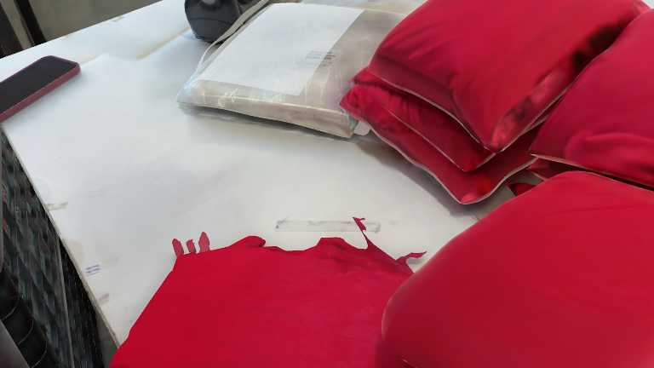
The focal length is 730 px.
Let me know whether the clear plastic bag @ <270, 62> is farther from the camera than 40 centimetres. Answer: Yep
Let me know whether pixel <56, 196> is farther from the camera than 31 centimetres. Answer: Yep
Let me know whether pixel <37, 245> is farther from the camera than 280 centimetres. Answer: Nope
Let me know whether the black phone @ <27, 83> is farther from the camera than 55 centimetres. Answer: Yep
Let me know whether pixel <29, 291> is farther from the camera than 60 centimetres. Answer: Yep
